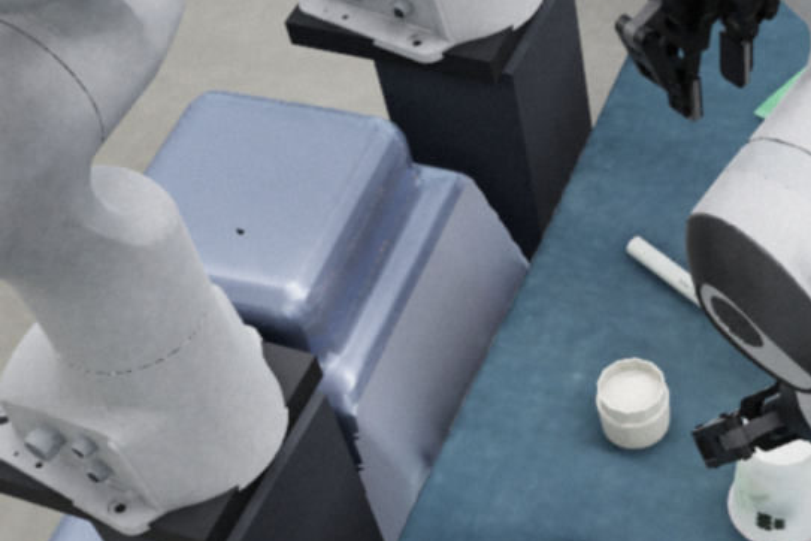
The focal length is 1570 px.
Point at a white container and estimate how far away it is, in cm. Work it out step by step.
Pixel: (645, 420)
Edge pixels: (632, 358), (632, 447)
Span in pixels = 447 − 358 = 89 px
True span ≈ 6.3 cm
Depth = focal length × true span ÷ span in pixels = 1570 × 6.3 ÷ 89 = 111.1 cm
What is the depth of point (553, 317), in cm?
119.8
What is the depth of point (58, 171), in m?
0.851
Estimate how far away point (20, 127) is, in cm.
82.3
